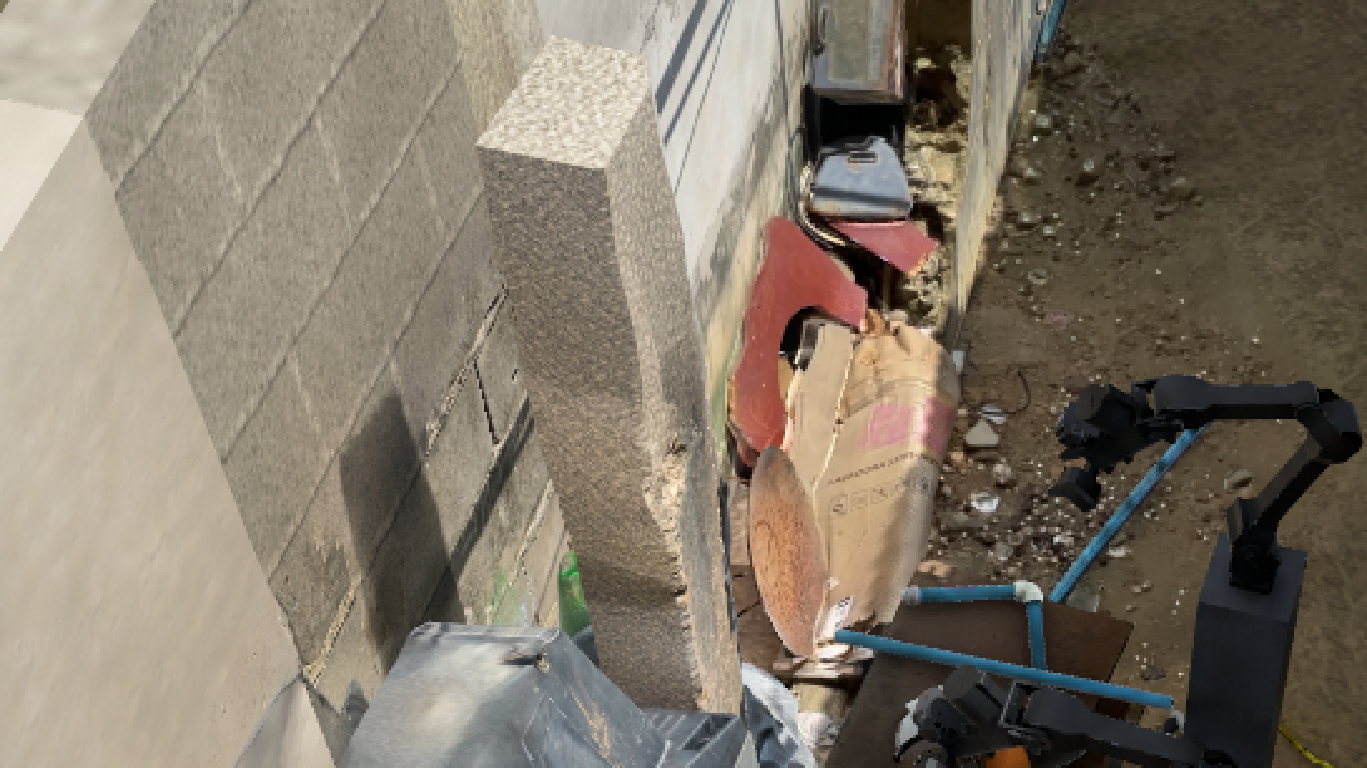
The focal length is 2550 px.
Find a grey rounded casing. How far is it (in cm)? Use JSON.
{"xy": [859, 176], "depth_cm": 529.9}
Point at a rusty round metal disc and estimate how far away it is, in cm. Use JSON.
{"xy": [798, 555], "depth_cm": 475.8}
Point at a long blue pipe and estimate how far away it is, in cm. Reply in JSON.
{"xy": [1150, 698], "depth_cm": 374.5}
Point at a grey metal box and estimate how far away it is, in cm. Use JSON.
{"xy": [844, 74], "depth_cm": 522.3}
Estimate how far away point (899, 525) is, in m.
4.726
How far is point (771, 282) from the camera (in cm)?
504.5
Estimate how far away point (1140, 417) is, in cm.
358.8
